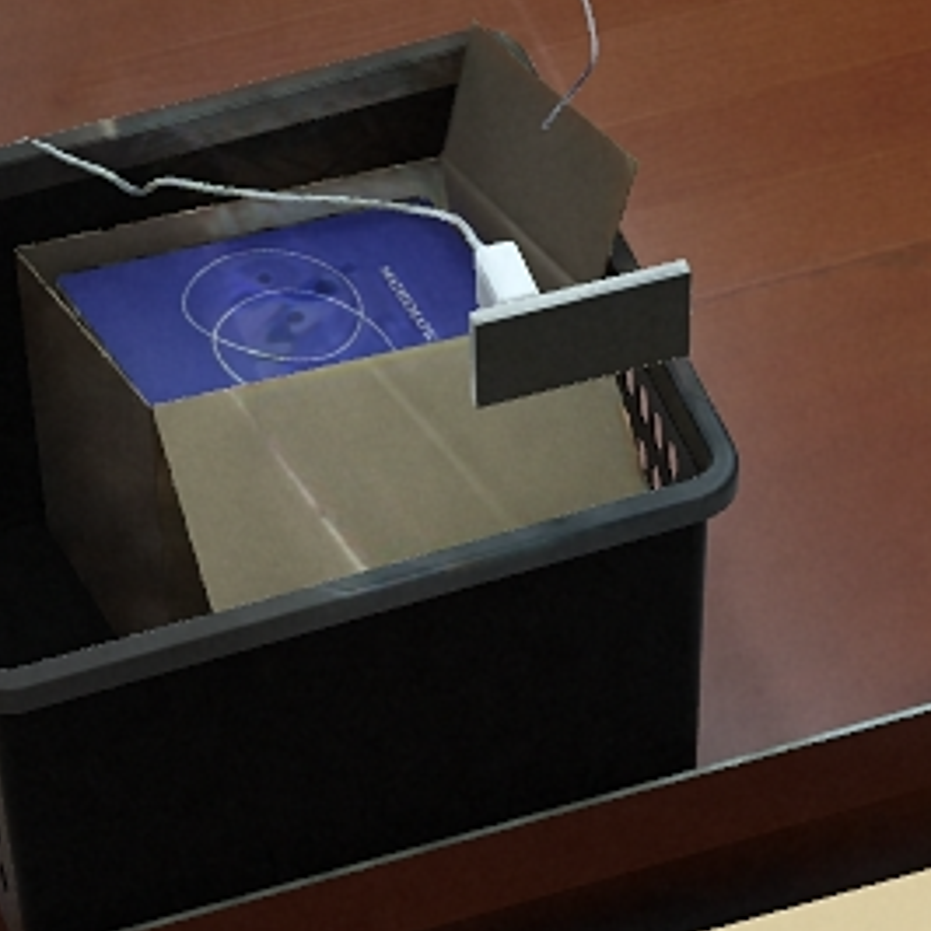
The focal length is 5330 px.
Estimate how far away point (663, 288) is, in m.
3.196
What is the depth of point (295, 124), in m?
3.631
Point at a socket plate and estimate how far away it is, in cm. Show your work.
Pixel: (516, 330)
Endpoints: (469, 361), (688, 306)
Span in pixels = √((688 - 469)² + (361 - 306)²) = 226 px
Real span ≈ 13.9 cm
Depth = focal length × real span / span in pixels = 5330 × 13.9 / 226 = 327.8 cm
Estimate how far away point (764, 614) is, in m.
3.790
